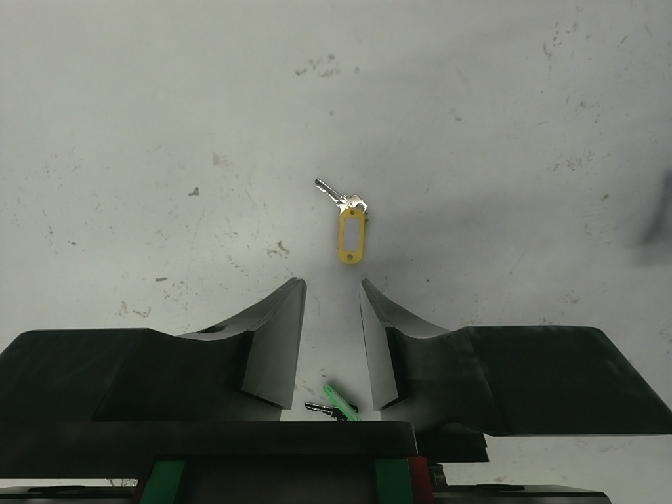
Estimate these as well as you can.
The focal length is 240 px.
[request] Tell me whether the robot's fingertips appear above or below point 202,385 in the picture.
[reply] Above.
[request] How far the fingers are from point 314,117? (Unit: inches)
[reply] About 5.7 in.
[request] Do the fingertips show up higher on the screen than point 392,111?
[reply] No.
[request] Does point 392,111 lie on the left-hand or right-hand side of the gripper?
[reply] Right.
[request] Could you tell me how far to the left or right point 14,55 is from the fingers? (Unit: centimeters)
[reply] 30.2 cm to the left.
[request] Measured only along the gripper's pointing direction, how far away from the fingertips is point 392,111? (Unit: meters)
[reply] About 0.136 m.
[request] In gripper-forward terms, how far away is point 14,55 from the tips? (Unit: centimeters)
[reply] About 20.8 cm.
